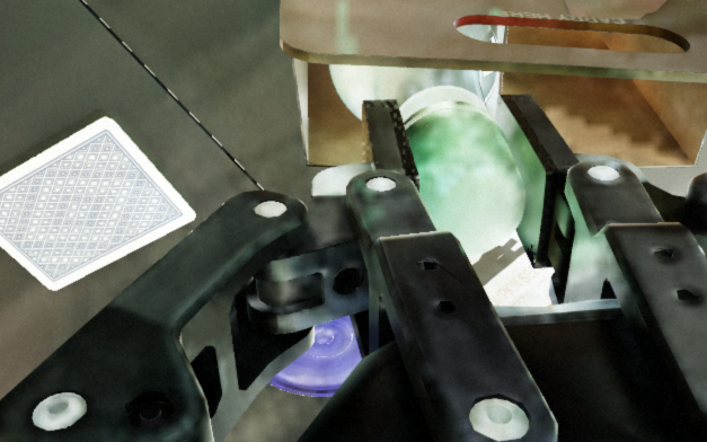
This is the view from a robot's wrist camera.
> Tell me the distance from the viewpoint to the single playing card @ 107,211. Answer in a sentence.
Relative to the camera, the single playing card @ 107,211 sits at a depth of 35.1 cm.
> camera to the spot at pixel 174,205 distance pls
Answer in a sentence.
The distance from the camera to the spot at pixel 174,205 comes out to 35.1 cm.
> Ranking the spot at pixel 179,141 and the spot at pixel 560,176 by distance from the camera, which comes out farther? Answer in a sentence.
Of the spot at pixel 179,141 and the spot at pixel 560,176, the camera is farther from the spot at pixel 179,141.
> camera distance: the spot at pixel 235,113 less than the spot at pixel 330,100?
No.
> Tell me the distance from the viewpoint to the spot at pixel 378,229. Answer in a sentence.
The estimated depth of the spot at pixel 378,229 from the camera is 11.4 cm.
